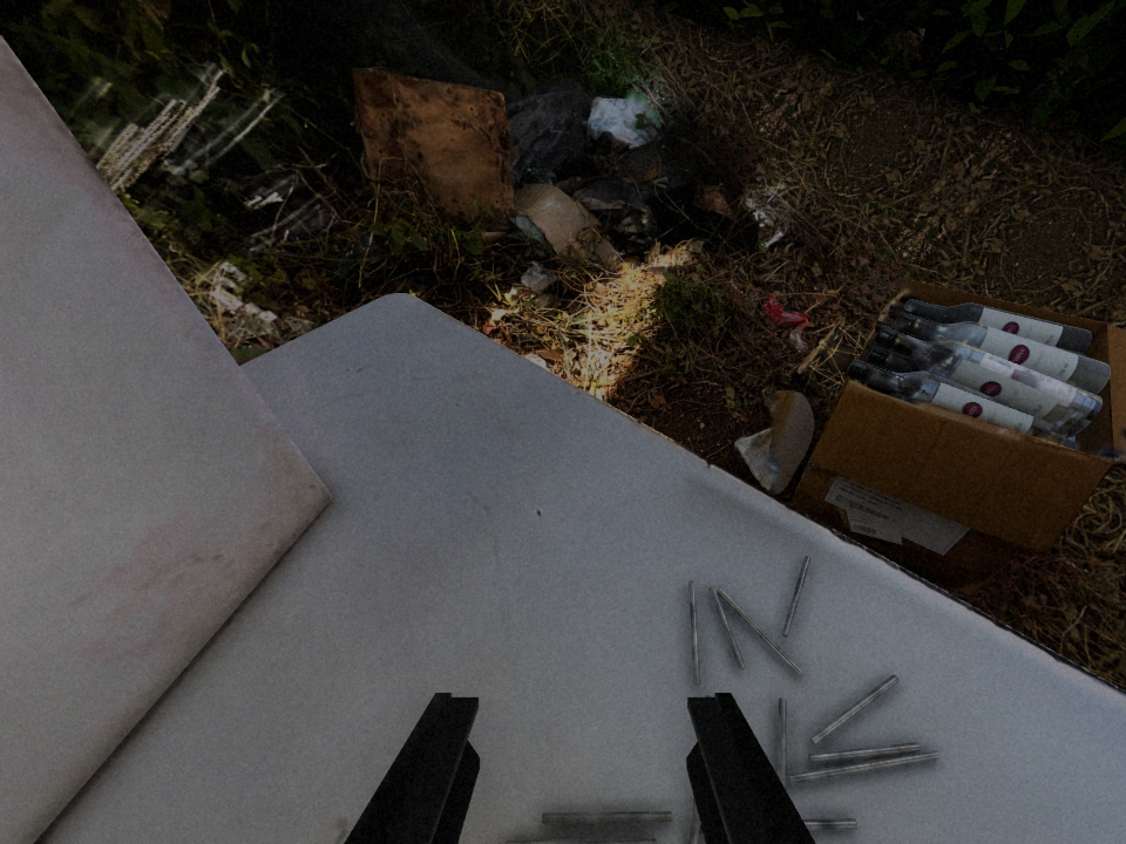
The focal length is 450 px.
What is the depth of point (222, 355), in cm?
16.8
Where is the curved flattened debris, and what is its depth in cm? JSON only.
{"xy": [785, 415], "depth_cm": 118.4}
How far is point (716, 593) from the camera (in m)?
0.204
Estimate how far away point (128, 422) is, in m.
0.145
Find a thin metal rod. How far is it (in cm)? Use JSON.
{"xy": [651, 815], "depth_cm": 15.2}
